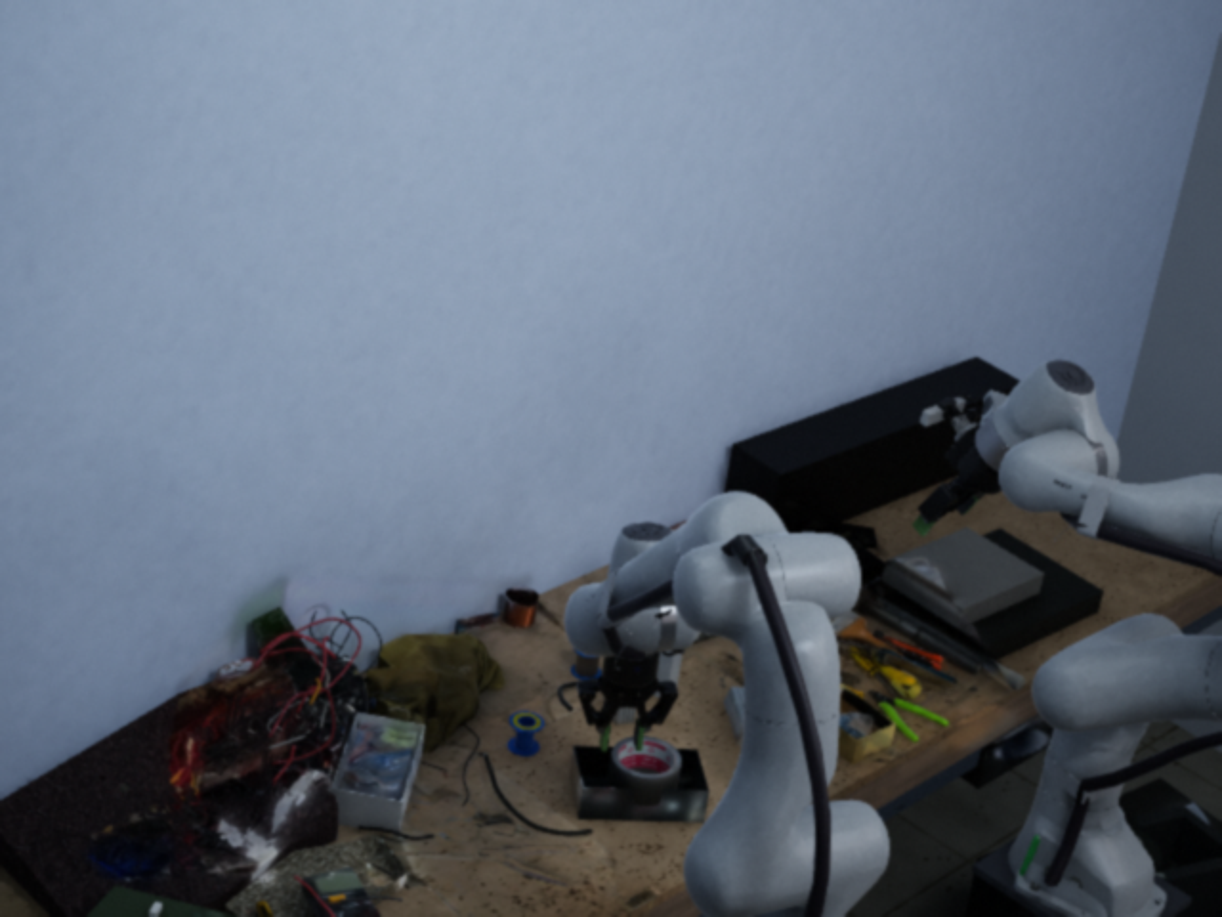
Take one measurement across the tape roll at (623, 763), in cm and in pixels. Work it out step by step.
Actual span ≈ 9.9 cm
Opposite edges: (609, 765), (679, 776)
Apparent span = √((679 - 609)² + (776 - 765)²) = 71 px
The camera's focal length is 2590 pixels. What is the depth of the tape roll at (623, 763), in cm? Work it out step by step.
Distance from the camera = focal length × actual span / apparent span = 2590 × 9.9 / 71 = 361.1 cm
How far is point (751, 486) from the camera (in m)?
4.276
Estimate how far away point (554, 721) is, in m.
3.810
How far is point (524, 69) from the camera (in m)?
3.533
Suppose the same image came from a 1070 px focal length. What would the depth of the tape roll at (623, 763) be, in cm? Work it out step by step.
Distance from the camera = focal length × actual span / apparent span = 1070 × 9.9 / 71 = 149.2 cm
